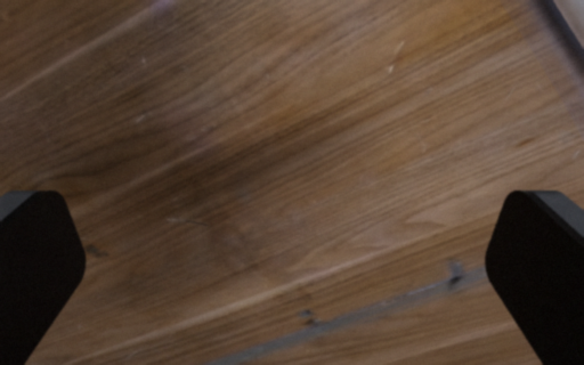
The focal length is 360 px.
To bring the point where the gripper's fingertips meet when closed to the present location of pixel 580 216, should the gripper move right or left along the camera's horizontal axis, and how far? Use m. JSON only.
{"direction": "right", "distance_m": 0.047}

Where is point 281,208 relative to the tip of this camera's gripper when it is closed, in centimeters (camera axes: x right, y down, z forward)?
(-0.9, 1.8, 25.5)

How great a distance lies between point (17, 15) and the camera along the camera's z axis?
0.252 m

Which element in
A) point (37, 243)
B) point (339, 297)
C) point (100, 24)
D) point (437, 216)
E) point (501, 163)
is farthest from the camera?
point (339, 297)

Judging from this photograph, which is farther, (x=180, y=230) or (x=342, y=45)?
(x=180, y=230)

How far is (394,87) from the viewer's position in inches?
10.87

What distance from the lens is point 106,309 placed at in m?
0.402

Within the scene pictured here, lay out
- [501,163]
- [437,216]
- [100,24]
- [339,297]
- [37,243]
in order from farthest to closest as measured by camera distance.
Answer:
1. [339,297]
2. [437,216]
3. [501,163]
4. [100,24]
5. [37,243]

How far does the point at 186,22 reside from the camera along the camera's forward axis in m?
0.254

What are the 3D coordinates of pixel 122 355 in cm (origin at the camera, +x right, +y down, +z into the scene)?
(-21.1, 21.5, 44.2)

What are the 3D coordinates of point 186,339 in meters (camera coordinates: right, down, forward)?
(-0.126, 0.188, 0.427)

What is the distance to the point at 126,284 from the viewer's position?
0.382 meters

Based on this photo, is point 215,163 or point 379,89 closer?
point 379,89

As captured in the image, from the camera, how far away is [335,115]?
288 millimetres

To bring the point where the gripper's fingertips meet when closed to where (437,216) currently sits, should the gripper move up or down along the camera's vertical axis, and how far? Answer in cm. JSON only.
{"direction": "down", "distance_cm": 2.6}

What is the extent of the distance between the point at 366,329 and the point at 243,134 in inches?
10.83

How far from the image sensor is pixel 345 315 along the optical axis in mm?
405

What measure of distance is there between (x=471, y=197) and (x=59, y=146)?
0.365 meters

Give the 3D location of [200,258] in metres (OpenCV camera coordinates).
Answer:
(-0.094, 0.077, 0.363)

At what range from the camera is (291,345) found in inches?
16.97

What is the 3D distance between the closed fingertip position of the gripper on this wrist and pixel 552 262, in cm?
4.8

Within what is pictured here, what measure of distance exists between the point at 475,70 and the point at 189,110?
8.78 inches

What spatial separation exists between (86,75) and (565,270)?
311 millimetres

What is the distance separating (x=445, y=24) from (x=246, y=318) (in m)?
0.350

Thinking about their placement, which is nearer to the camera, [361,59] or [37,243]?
[37,243]

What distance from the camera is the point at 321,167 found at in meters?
0.311

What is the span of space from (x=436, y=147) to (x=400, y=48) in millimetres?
90
